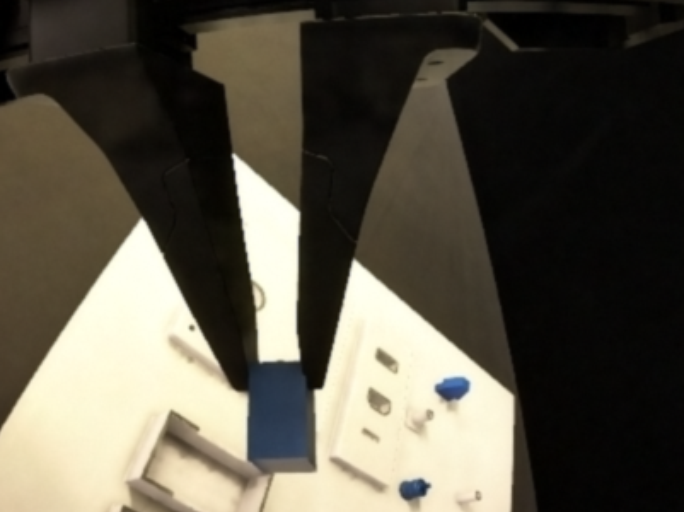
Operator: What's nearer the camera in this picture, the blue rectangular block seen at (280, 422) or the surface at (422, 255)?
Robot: blue rectangular block seen at (280, 422)
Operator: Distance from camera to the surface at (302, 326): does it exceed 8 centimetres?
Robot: Yes.
